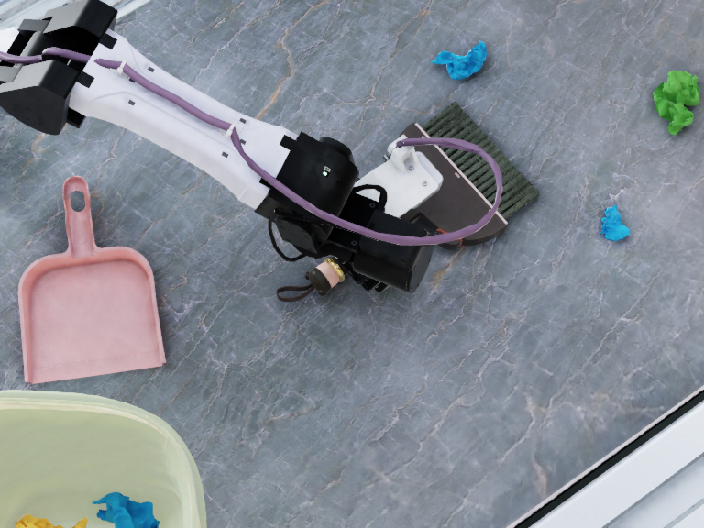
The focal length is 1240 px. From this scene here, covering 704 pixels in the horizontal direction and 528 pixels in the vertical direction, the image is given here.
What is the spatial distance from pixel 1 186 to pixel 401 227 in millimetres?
489

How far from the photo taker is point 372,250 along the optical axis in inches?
42.28

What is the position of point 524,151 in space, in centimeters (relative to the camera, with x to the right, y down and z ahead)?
(18.8, -12.2, 134.8)

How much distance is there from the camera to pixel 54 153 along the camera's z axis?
133.7 cm

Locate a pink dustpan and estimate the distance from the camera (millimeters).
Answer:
(82, 334), 1271 millimeters

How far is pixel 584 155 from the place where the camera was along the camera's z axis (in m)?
1.348

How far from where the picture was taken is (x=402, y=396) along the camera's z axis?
1259 millimetres

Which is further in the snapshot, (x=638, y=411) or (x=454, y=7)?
(x=454, y=7)

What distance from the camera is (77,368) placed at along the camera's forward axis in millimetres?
1260

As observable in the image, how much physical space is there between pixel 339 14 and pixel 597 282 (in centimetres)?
41.7

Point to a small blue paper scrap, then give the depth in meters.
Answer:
(615,220), 1.317 meters

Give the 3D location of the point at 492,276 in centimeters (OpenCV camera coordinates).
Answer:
(14.8, 1.3, 130.2)

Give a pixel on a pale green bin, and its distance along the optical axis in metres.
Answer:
[60, 407], 0.952 metres

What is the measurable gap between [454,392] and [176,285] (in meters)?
0.309

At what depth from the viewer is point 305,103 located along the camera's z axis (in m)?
1.362

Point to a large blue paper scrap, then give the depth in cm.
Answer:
(129, 510), 117.8 cm

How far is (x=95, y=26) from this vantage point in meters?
1.005

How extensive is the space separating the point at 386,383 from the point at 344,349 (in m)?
0.056

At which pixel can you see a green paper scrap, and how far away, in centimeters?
[677,95], 134.2 centimeters

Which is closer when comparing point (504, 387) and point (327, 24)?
point (504, 387)

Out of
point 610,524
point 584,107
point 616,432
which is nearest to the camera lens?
point 610,524

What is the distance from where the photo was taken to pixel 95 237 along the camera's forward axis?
1.307 m
